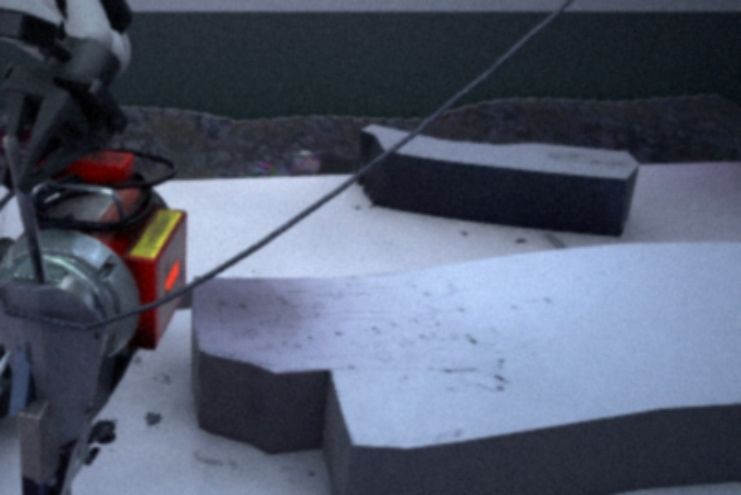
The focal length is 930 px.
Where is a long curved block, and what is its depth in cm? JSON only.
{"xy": [604, 201], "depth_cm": 206.9}
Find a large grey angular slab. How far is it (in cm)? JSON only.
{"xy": [433, 335], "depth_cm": 142.3}
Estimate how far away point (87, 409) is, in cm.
89.3
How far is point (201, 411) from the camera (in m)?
1.41
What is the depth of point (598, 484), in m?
1.31
